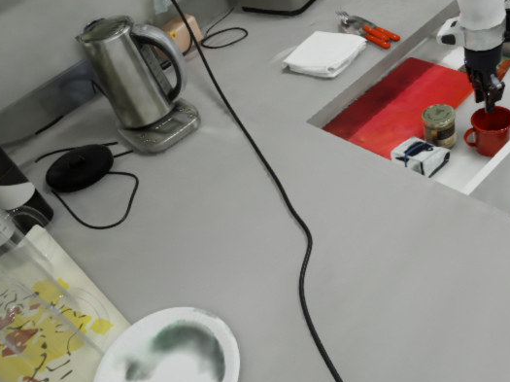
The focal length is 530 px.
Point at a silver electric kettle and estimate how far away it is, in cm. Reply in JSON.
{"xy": [115, 52], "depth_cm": 116.2}
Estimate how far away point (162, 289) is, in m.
0.949
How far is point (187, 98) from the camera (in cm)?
138.4
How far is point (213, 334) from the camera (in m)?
0.839
